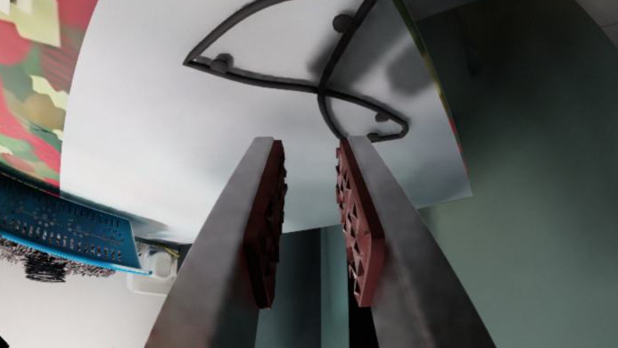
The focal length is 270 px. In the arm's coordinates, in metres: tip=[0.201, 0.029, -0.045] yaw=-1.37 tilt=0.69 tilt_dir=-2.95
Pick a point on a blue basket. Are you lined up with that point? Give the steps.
Blue basket: at (127, 250)
Where the gripper would land, going straight down: (310, 87)
Gap right in the image: about -0.208 m
Gap up in the image: about -0.194 m
Image right, in the arm's axes = (cos(yaw), sin(yaw)) = (cos(-1.37), sin(-1.37)) = (0.199, -0.980)
Image up, in the arm's axes = (-sin(yaw), cos(yaw)) = (0.980, 0.199)
Move = gap right * image right + gap up * image up = -0.208 * (0.199, -0.980) + (-0.194) * (0.980, 0.199) = (-0.232, 0.165) m
New position = tip + move = (0.201, 0.029) + (-0.232, 0.165) = (-0.031, 0.194) m
Length of the move = sqrt((-0.232)^2 + 0.165^2) = 0.285 m
Lined up (within 0.02 m)? 0.285 >= 0.02, so no
